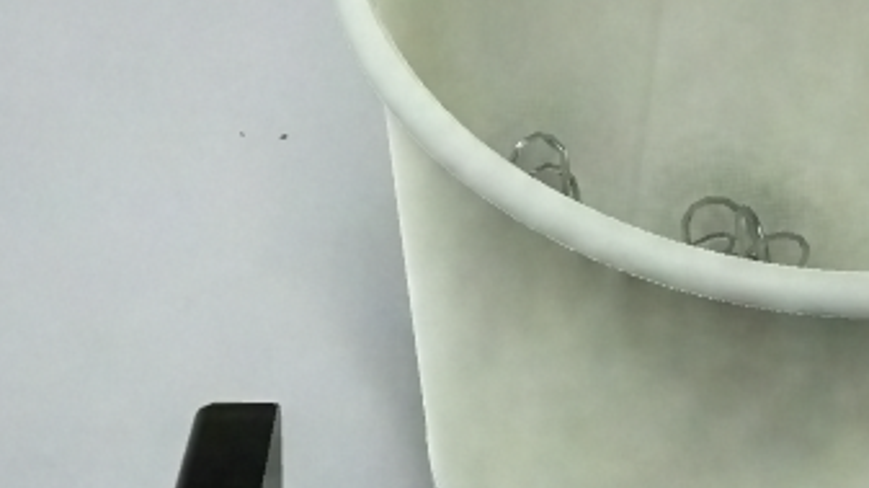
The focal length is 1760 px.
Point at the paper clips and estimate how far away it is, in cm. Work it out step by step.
Pixel: (761, 254)
Endpoints: (683, 215), (809, 247)
Size in pixels = √((809 − 683)² + (247 − 215)²) = 130 px
Physical size ≈ 1.7 cm
Distance from the camera = focal length × physical size ÷ size in pixels = 1760 × 1.7 ÷ 130 = 23.0 cm
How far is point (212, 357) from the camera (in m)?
0.264
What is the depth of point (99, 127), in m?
0.291
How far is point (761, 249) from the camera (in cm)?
23.4
